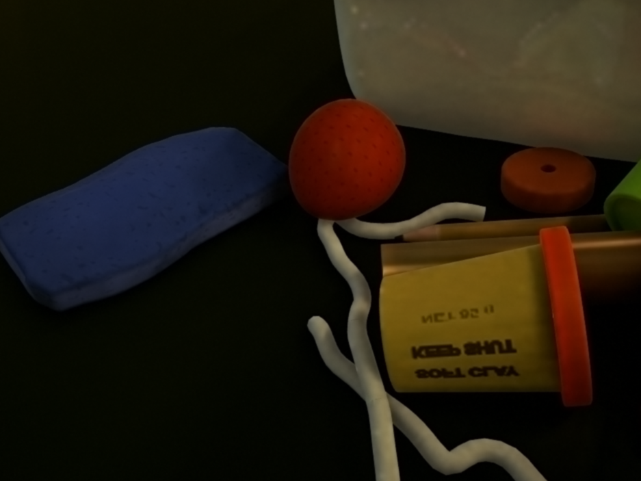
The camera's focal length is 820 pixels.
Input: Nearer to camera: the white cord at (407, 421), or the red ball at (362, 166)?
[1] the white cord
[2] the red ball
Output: 1
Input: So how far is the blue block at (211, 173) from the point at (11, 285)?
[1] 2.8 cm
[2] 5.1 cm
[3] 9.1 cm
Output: 3
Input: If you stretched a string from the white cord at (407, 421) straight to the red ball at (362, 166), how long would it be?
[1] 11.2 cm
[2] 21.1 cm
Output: 1
